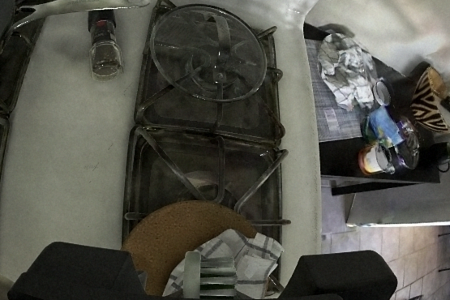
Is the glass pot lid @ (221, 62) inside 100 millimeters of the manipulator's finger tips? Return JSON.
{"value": false}
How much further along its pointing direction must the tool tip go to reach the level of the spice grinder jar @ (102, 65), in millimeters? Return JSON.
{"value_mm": 195}
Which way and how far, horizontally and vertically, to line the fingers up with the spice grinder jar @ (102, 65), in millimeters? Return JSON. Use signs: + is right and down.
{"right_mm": -131, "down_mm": -136}
